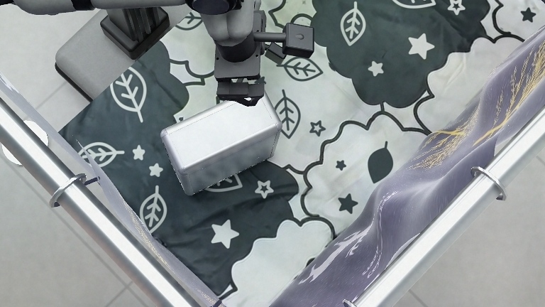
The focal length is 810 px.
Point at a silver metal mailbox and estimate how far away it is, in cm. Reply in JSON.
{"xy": [197, 138], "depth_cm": 149.6}
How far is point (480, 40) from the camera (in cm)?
186.7
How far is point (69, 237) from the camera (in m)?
2.461
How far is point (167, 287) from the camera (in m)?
0.558
